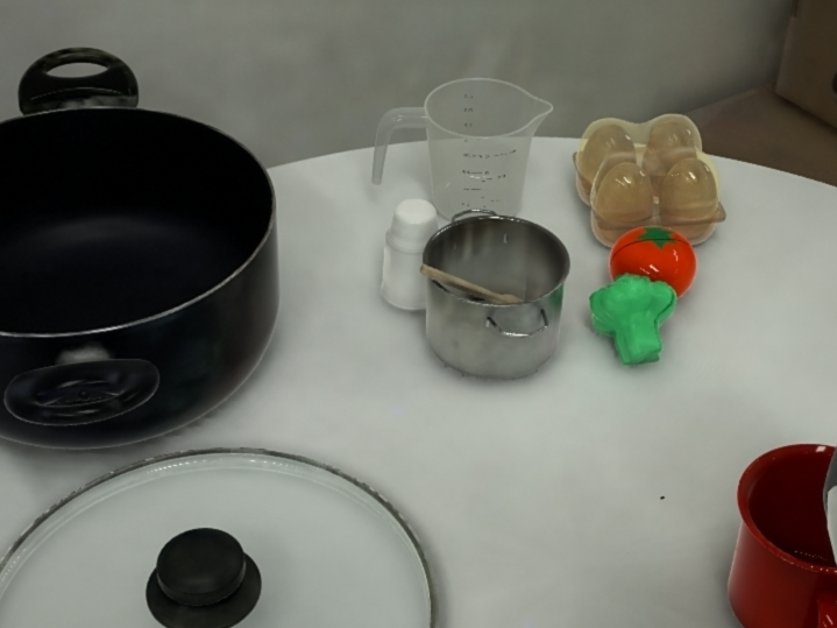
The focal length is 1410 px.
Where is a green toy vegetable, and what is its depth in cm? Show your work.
Location: (615, 307)
Edge pixels: (618, 350), (639, 276)
Span in pixels = √((639 − 618)² + (350 − 276)²) = 77 px
Real span ≈ 5.2 cm
Depth = focal length × real span / span in pixels = 1410 × 5.2 / 77 = 95.2 cm
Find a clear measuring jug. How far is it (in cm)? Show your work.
Location: (468, 141)
Edge pixels: (381, 118), (527, 167)
Span in pixels = √((527 − 381)² + (167 − 118)²) = 154 px
Real span ≈ 11.2 cm
Depth = focal length × real span / span in pixels = 1410 × 11.2 / 154 = 102.5 cm
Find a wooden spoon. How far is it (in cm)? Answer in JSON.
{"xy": [469, 288], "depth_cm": 90.7}
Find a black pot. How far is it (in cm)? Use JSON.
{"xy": [168, 244], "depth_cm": 101.4}
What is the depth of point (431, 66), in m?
1.370
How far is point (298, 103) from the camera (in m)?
1.303
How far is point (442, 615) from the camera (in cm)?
78.0
